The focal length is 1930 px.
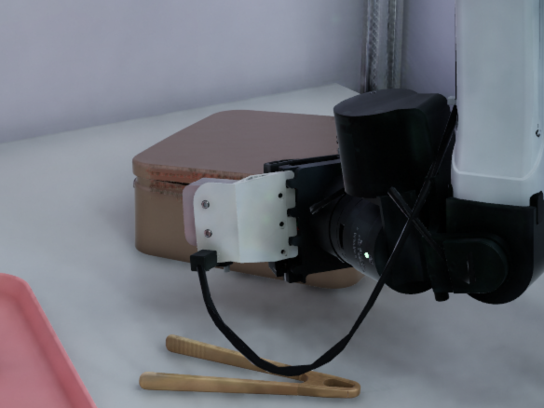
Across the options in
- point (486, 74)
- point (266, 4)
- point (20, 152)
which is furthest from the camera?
point (266, 4)

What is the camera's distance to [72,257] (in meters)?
1.481

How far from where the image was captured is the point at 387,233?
1.206 meters

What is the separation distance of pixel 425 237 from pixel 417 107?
80 mm

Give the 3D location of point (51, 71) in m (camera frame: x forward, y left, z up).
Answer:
(1.734, 0.199, 0.120)

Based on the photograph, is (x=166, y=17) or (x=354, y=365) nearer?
(x=354, y=365)

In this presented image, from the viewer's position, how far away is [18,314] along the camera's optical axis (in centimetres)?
136.9

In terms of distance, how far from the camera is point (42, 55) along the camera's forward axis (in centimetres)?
172.3

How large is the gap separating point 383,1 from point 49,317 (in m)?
0.641

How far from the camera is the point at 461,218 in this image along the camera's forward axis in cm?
117.8

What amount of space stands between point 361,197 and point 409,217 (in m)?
0.040

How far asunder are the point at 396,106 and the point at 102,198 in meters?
0.462

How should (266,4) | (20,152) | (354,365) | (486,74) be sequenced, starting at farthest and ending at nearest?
1. (266,4)
2. (20,152)
3. (354,365)
4. (486,74)

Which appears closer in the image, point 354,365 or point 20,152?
point 354,365

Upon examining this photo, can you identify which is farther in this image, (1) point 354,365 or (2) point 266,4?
(2) point 266,4

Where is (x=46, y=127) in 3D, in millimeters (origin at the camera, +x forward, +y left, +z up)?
(1749, 205, 70)

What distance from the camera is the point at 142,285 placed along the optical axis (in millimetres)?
1434

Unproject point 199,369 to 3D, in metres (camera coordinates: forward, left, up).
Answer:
(1.303, 0.049, -0.111)

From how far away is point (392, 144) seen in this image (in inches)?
47.04

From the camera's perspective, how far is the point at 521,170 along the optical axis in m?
1.156

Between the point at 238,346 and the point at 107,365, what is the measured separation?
123mm

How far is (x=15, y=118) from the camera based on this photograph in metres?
1.728

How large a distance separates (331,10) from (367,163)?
70.9 centimetres
